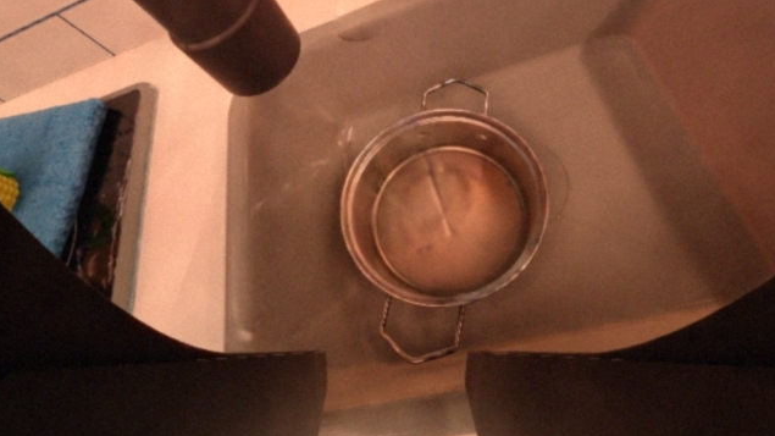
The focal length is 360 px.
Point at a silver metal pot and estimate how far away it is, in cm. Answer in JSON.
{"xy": [446, 243], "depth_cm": 19.6}
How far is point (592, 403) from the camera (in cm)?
4.2
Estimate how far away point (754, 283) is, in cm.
15.3
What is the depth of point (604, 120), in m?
0.196
